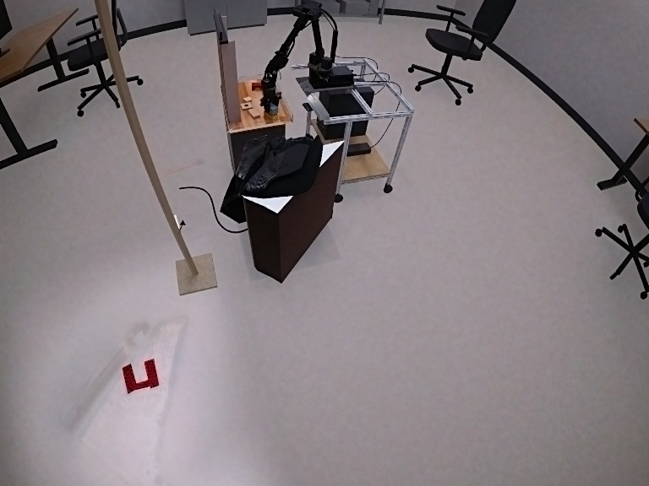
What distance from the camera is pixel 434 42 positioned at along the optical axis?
2.222 m

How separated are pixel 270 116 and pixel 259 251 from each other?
553 mm

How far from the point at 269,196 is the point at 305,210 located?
0.769 feet

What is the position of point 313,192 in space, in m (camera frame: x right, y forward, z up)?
(-0.041, 1.277, 0.193)

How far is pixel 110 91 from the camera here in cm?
213.4

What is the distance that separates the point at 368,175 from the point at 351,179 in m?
0.099

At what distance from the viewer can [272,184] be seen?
3.599ft

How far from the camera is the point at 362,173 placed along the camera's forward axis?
1.672 metres

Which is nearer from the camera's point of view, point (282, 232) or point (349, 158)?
point (282, 232)

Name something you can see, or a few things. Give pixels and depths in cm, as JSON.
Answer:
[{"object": "dark brown box", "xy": [269, 236], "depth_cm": 121.3}, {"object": "black jacket", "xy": [299, 158], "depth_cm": 112.5}]

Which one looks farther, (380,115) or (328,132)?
(328,132)

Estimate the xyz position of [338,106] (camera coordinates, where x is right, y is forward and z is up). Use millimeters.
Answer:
(72, 1625, 703)

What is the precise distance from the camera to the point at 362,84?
1.505 meters

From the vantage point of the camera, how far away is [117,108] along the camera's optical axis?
2.162 m

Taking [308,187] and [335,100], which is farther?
[335,100]

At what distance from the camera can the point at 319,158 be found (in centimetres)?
119.6

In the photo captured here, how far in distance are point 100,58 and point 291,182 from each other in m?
2.073

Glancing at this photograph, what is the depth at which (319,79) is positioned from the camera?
1330 millimetres
